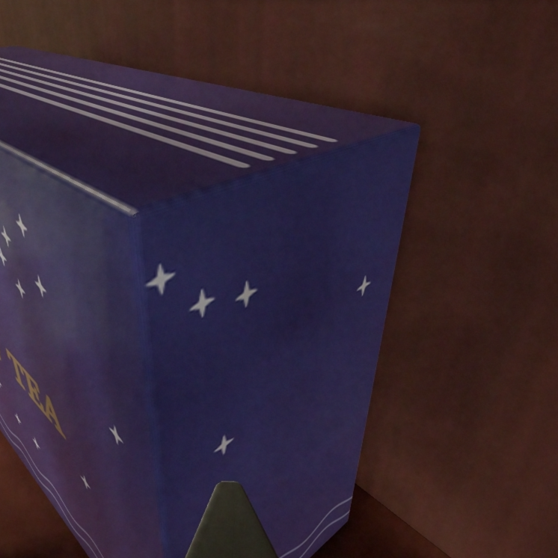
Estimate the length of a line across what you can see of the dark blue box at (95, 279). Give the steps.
Real size ≈ 24.4 cm
Opposite edges: (53, 506), (135, 68)
Size in the image = √((135 − 53)² + (506 − 68)²) = 446 px
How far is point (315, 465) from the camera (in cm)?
24.4
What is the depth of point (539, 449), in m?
0.227
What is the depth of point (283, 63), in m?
0.265
